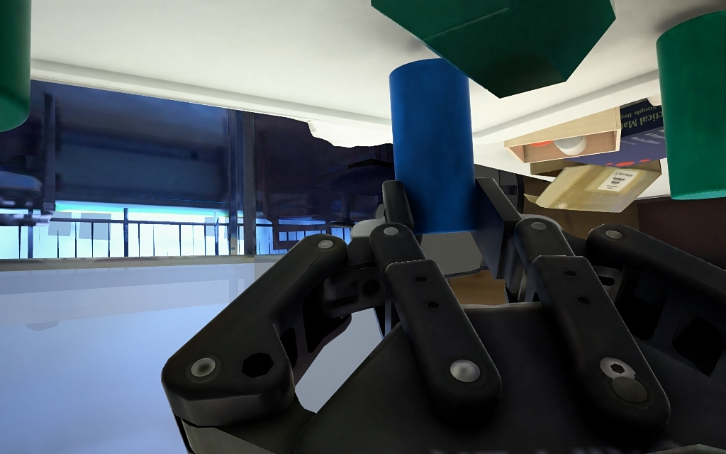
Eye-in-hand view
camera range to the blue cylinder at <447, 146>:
6.0 in
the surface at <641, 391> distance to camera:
2.7 in
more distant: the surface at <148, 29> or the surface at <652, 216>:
The surface at <652, 216>
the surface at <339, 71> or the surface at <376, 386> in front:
The surface at <376, 386>
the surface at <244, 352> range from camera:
3.3 in
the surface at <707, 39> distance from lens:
5.8 in
